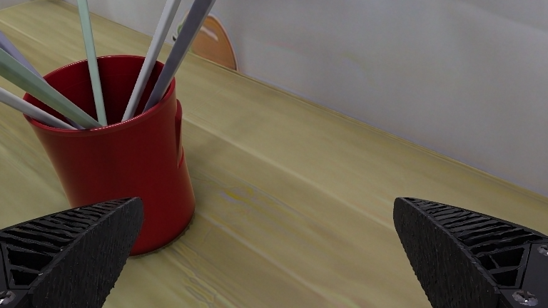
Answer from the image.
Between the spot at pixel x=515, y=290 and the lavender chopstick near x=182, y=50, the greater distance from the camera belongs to the lavender chopstick near x=182, y=50.
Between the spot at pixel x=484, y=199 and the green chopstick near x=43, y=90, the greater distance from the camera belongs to the spot at pixel x=484, y=199.
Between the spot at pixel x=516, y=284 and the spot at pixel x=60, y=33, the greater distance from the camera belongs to the spot at pixel x=60, y=33.
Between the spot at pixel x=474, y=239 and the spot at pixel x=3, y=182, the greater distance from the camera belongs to the spot at pixel x=3, y=182.
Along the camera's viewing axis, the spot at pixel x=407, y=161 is 39 cm out.
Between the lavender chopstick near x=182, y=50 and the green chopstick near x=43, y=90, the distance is 7 cm.
